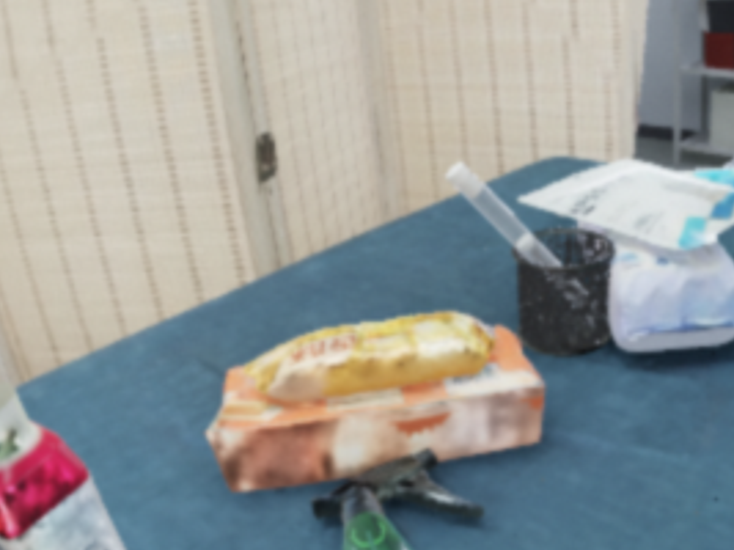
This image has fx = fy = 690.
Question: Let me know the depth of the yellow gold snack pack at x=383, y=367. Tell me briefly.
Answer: That's 45.7 cm.

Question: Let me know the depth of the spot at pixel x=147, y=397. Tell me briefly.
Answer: That's 60.1 cm.

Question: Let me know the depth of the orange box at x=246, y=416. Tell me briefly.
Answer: That's 46.5 cm.

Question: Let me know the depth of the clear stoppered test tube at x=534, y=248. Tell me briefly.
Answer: That's 56.8 cm.

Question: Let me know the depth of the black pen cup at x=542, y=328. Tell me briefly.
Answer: That's 57.2 cm.

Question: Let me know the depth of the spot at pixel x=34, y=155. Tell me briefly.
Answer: That's 79.2 cm.

